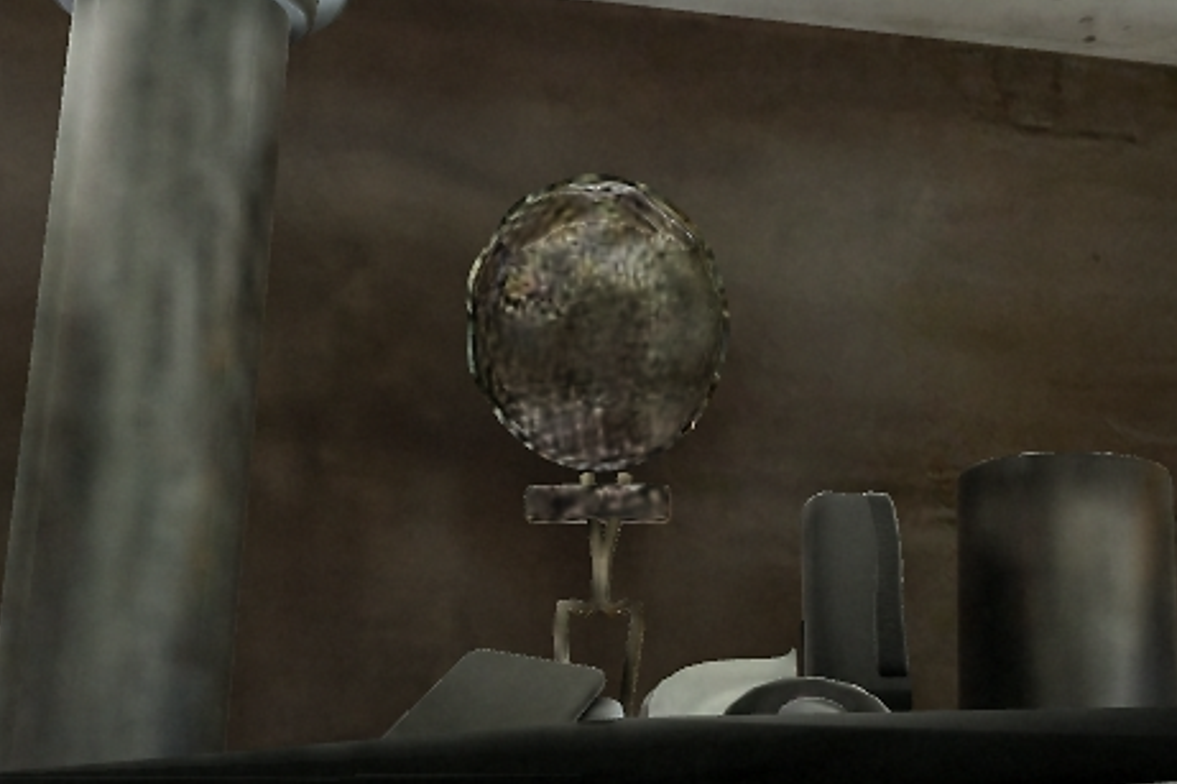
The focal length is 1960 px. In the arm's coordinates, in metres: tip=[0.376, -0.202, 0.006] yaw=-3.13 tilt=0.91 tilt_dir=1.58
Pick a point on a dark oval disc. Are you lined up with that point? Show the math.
Dark oval disc: at (647, 320)
Going straight down, the gripper lands at: (1136, 482)
Gap right in the picture ≈ -0.051 m
Gap up in the picture ≈ -0.084 m, ignoring height (the point only appears above the landing spot because of the viewpoint)
Picture right, in the arm's axes = (cos(yaw), sin(yaw)) = (cos(-3.13), sin(-3.13)) = (-1.000, -0.012)
Picture up, in the arm's axes = (-sin(yaw), cos(yaw)) = (0.012, -1.000)
Move = gap right · picture right + gap up · picture up = -0.051 · (-1.000, -0.012) + (-0.084) · (0.012, -1.000) = (0.050, 0.085) m
Goal = tip + move = (0.376, -0.202) + (0.050, 0.085) = (0.426, -0.117) m
Distance to move = √(0.050² + 0.085²) = 0.099 m
Lined up (within 0.02 m)? 0.099 ≥ 0.02, so no
